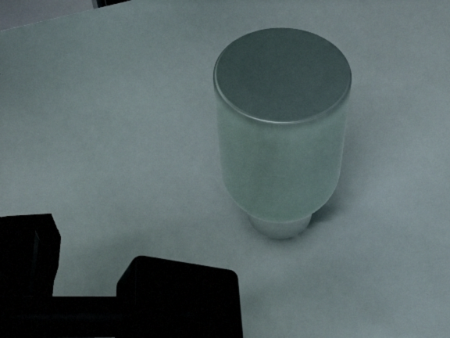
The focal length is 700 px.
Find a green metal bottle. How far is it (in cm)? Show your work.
Position in the image: (274, 90)
Opposite edges: (217, 133), (345, 133)
Apparent span = 345 - 217 = 128 px
Actual span ≈ 6.8 cm
Depth = focal length * actual span / apparent span = 700 * 6.8 / 128 = 37.2 cm
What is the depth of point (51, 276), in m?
0.29
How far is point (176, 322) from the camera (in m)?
0.24
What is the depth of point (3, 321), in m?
0.23
